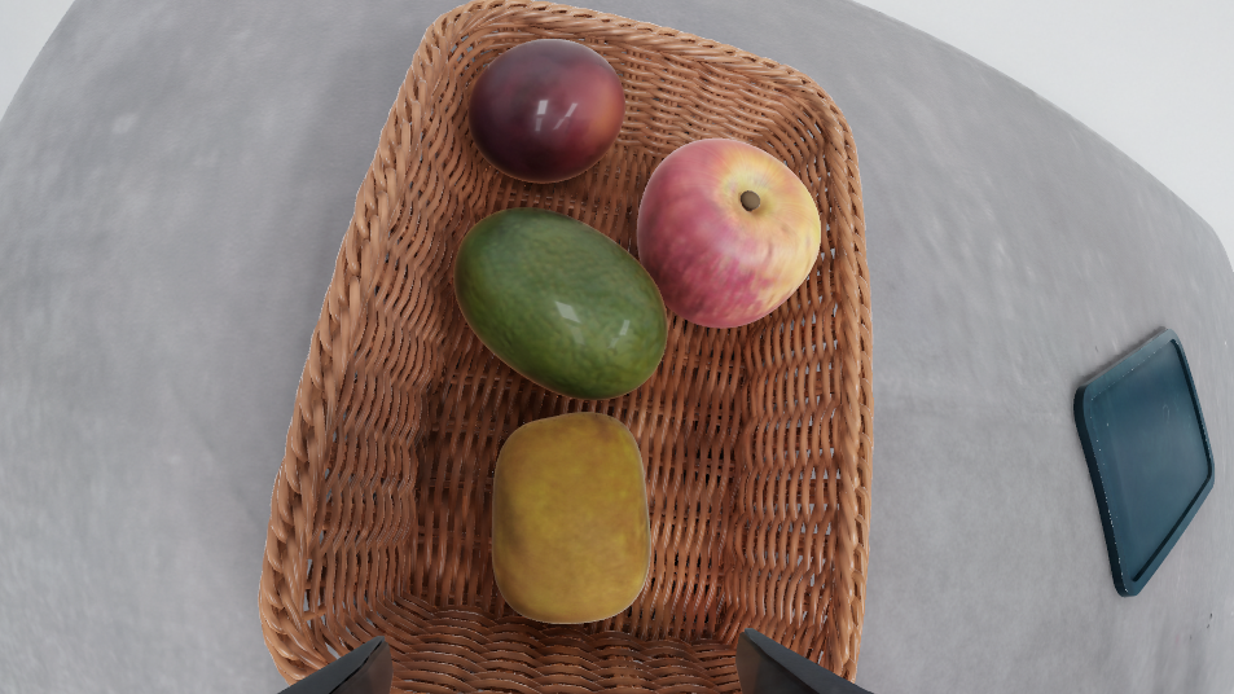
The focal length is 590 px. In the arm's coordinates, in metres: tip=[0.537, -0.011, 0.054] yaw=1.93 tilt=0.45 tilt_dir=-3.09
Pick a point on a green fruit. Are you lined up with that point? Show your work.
Green fruit: pixel (540, 289)
Spot straight below the gripper: (526, 618)
Gap right in the image ≈ 0.000 m
Gap up in the image ≈ 0.107 m
Image right, in the arm's axes = (cos(yaw), sin(yaw)) = (cos(1.93), sin(1.93)) = (-0.352, 0.936)
Image up, in the arm's axes = (-sin(yaw), cos(yaw)) = (-0.936, -0.352)
Move = gap right * image right + gap up * image up = 0.000 * (-0.352, 0.936) + 0.107 * (-0.936, -0.352) = (-0.100, -0.038) m
New position = tip + move = (0.537, -0.011) + (-0.100, -0.038) = (0.437, -0.049) m
Distance to move = sqrt((-0.100)^2 + (-0.038)^2) = 0.107 m
Lined up (within 0.02 m)? 0.107 >= 0.02, so no
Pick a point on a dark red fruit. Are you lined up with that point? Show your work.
Dark red fruit: pixel (525, 109)
Spot straight below the gripper: (526, 618)
Gap right in the image ≈ -0.006 m
Gap up in the image ≈ 0.185 m
Image right, in the arm's axes = (cos(yaw), sin(yaw)) = (cos(1.93), sin(1.93)) = (-0.352, 0.936)
Image up, in the arm's axes = (-sin(yaw), cos(yaw)) = (-0.936, -0.352)
Move = gap right * image right + gap up * image up = -0.006 * (-0.352, 0.936) + 0.185 * (-0.936, -0.352) = (-0.171, -0.071) m
New position = tip + move = (0.537, -0.011) + (-0.171, -0.071) = (0.366, -0.082) m
Distance to move = sqrt((-0.171)^2 + (-0.071)^2) = 0.185 m
Lined up (within 0.02 m)? 0.185 >= 0.02, so no
